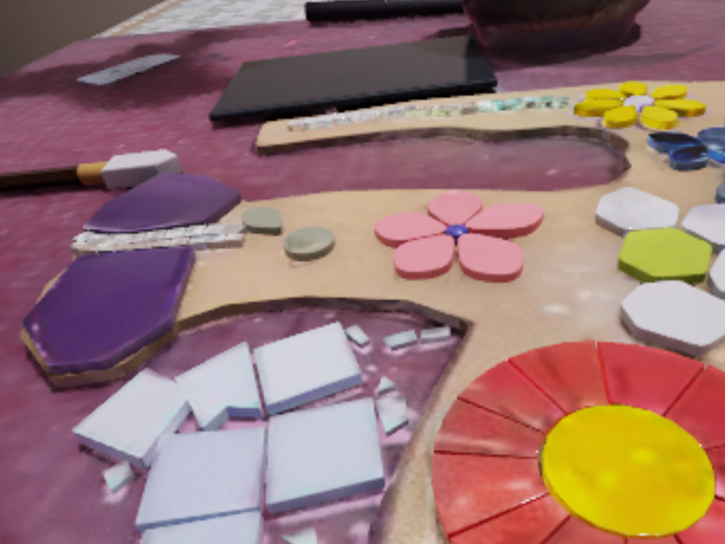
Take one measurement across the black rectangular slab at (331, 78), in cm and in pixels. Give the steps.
Real span ≈ 12.1 cm
Opposite edges: (223, 92), (486, 60)
Span in the image = √((486 - 223)² + (92 - 60)²) = 265 px
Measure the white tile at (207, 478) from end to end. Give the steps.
Real span ≈ 2.1 cm
Opposite edges: (146, 483), (265, 475)
Span in the image = √((265 - 146)² + (483 - 475)²) = 119 px
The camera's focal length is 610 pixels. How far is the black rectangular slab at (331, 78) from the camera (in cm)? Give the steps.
Depth = focal length · real span / span in the image = 610 · 12.1 / 265 = 27.9 cm
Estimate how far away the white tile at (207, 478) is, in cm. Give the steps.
Depth = focal length · real span / span in the image = 610 · 2.1 / 119 = 10.8 cm
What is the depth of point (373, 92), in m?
0.255
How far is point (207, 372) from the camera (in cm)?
12.8
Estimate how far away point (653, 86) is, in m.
0.231
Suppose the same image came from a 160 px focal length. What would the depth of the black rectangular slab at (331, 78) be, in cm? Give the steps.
Depth = focal length · real span / span in the image = 160 · 12.1 / 265 = 7.3 cm
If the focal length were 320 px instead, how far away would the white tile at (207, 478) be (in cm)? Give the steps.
Depth = focal length · real span / span in the image = 320 · 2.1 / 119 = 5.6 cm
